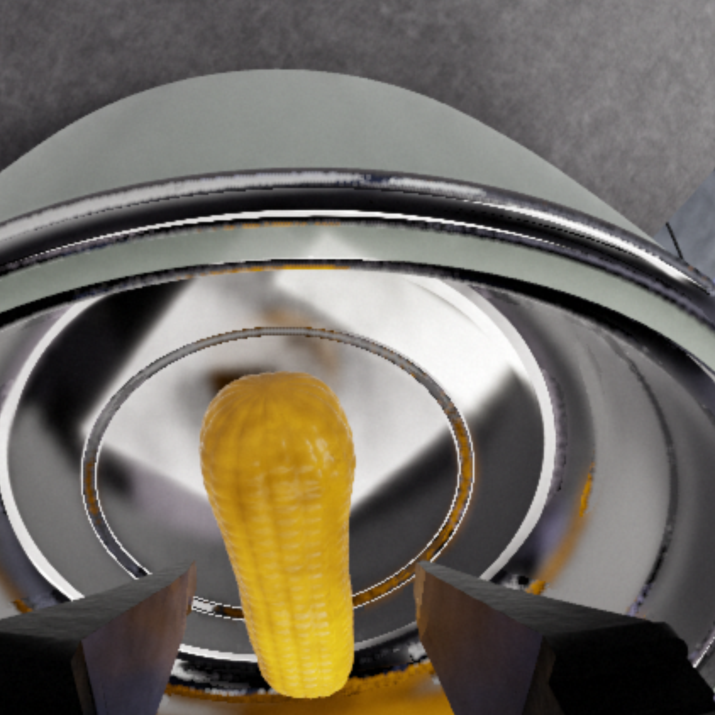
Comparing point (222,116) and the yellow corn at (305,434), the more distant object is the yellow corn at (305,434).
From the viewpoint of this photo, point (392,338) is 6.3 inches away.
Measured in 3D, the distance from the yellow corn at (305,434) to point (651,353) is 3.1 inches.
The range offset of point (268,343) beyond point (248,421) is 0.9 inches.
Looking through the camera, point (651,353) is about 3.2 inches away.
Point (83,349) lies at roughly 5.9 inches from the camera.
Along the camera's viewing axis, point (659,136) is 7.7 inches out.
